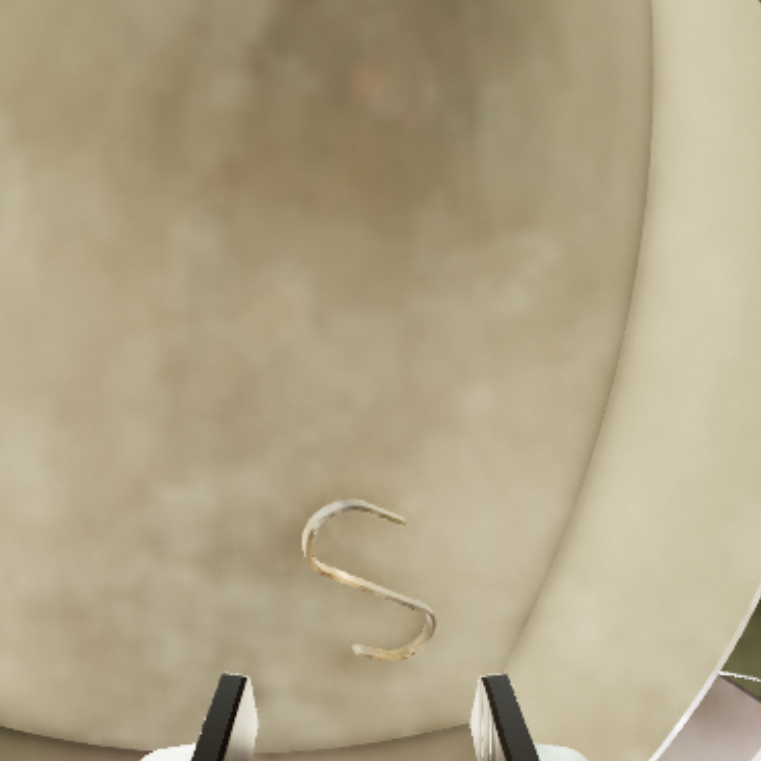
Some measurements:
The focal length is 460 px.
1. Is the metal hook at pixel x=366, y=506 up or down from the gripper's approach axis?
up
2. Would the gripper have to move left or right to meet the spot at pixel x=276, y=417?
left
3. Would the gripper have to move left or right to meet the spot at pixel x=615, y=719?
right
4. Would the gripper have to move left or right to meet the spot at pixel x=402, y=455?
right
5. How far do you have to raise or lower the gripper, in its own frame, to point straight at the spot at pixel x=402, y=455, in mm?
up 55 mm
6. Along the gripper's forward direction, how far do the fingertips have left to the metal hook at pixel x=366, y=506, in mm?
about 29 mm
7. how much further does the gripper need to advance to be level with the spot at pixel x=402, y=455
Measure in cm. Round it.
about 4 cm
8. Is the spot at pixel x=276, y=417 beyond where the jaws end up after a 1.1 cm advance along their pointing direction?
yes
